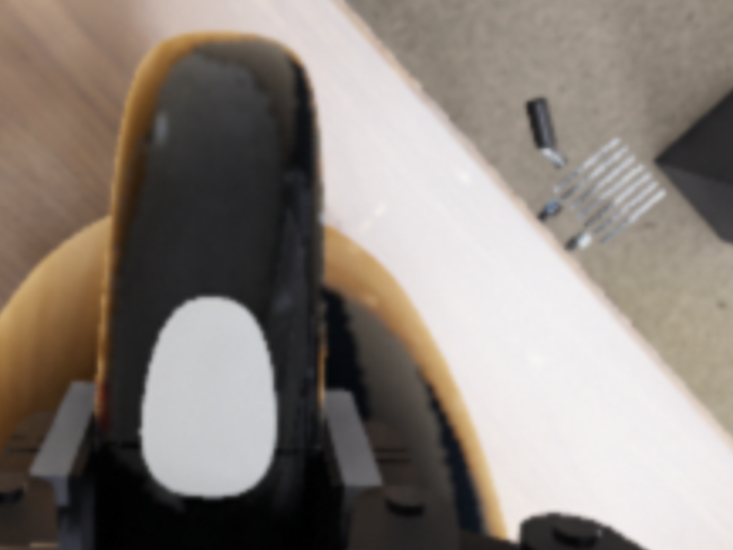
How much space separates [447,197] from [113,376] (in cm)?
25.7

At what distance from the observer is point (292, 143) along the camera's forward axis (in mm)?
156

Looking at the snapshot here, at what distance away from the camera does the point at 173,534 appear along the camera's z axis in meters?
0.12

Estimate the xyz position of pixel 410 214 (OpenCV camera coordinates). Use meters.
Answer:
(0.015, -0.022, 0.374)

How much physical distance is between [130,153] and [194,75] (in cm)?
2.5

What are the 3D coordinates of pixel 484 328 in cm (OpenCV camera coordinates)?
(4.4, 2.2, 38.9)

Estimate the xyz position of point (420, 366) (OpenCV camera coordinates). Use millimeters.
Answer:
(12, 22, 238)

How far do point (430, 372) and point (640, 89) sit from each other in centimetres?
110.5

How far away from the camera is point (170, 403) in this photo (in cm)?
11.9

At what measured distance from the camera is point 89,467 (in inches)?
4.95

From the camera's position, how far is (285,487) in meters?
0.13

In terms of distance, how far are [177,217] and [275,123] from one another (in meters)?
0.03

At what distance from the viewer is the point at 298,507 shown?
0.418 ft

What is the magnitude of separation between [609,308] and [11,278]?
0.23m

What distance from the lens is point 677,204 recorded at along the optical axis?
4.317 feet

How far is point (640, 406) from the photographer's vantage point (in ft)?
1.33

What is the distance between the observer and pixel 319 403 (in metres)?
0.14
